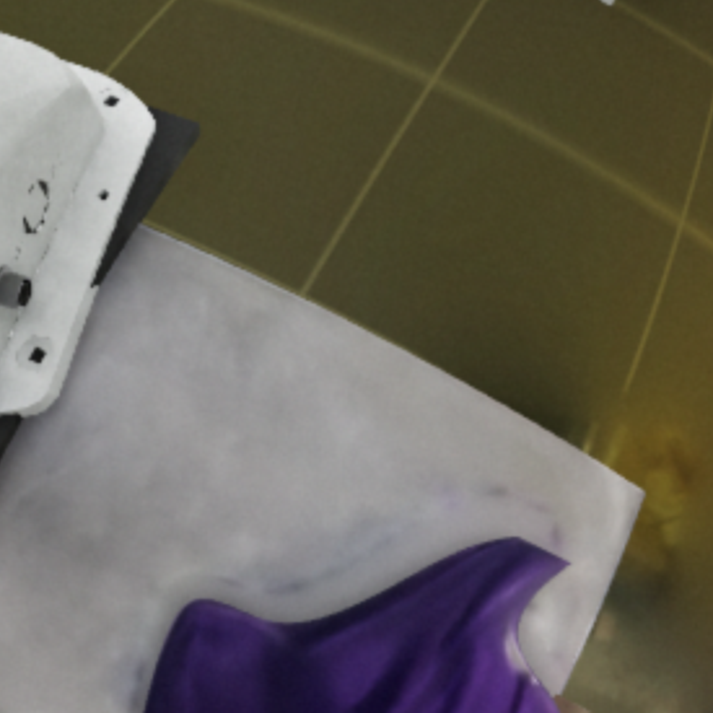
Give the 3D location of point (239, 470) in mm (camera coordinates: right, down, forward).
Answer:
(-46, 45, 274)

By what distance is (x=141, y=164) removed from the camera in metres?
0.306

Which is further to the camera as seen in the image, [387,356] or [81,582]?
[387,356]

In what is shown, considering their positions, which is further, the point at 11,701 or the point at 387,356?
the point at 387,356

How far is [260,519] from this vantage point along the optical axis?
268 millimetres

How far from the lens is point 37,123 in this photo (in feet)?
0.786

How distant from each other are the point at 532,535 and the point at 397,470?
0.207 ft

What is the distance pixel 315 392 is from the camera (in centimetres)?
28.8

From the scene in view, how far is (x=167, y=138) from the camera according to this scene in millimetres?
313

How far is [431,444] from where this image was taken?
28.8cm

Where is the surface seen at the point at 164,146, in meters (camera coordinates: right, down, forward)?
(-0.084, -0.100, 0.311)

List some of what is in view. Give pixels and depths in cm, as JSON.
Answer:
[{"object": "purple cloth", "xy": [400, 696], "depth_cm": 24.6}]

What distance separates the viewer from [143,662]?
24.3 centimetres

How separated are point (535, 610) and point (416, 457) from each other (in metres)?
0.080

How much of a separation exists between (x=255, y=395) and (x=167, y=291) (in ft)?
0.197

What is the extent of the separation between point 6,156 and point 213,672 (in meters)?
0.206

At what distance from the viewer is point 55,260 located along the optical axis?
0.282m
